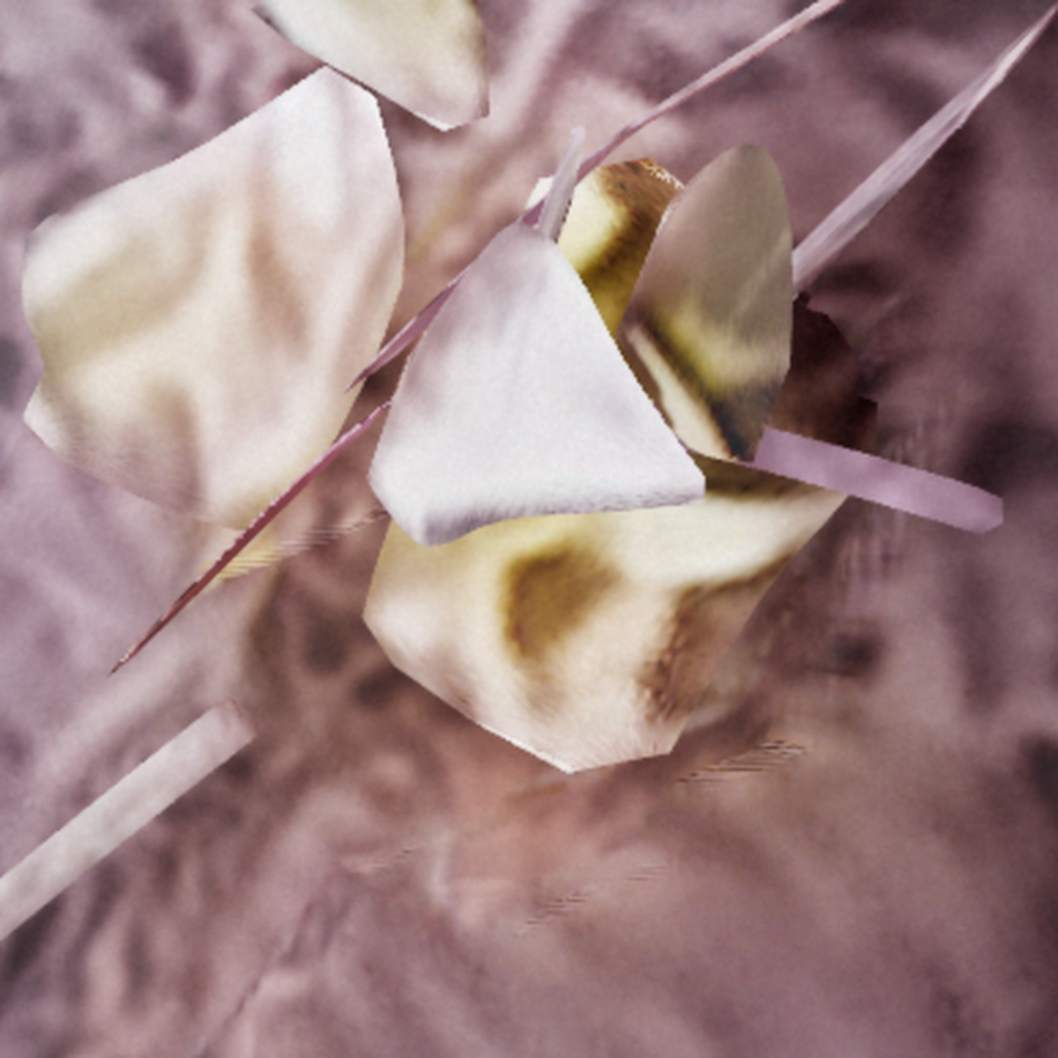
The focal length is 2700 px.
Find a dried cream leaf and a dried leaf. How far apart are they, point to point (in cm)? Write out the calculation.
Dried cream leaf: pixel (231, 392), depth ≈ 20.5 cm
Dried leaf: pixel (386, 39), depth ≈ 21.0 cm
Difference across the image ≈ 3.0 cm
Depth difference = 21.0 - 20.5 = 0.5 cm
Straight-line distance = √(difference across the image² + depth difference²) = √(3.0² + 0.5²) = 3.0 cm
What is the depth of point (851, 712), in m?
0.161
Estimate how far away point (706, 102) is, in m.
0.191
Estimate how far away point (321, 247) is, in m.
0.206
